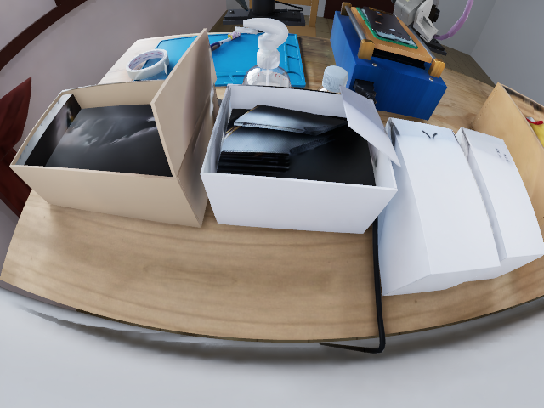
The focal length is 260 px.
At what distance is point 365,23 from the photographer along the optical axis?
1.201 ft

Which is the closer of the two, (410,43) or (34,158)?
(34,158)

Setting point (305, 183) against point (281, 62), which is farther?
point (281, 62)

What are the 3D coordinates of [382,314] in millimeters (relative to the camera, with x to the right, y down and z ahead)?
(119, 120, 243)

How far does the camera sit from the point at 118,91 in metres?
0.293

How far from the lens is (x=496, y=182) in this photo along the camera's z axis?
0.219 meters

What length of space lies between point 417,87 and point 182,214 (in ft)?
1.305

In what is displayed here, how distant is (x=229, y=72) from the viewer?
1.454 ft

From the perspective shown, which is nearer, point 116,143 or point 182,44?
point 116,143

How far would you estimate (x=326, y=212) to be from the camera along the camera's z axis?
0.836ft

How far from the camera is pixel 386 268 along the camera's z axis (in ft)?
0.843

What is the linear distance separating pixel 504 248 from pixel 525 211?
8.2 centimetres

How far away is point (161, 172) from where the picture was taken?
0.841 feet

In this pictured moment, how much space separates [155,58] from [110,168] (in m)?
0.385

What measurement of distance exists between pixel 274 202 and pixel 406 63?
337 mm

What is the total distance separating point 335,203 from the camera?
0.779 feet

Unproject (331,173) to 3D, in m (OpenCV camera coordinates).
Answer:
(0.061, -0.031, 0.256)

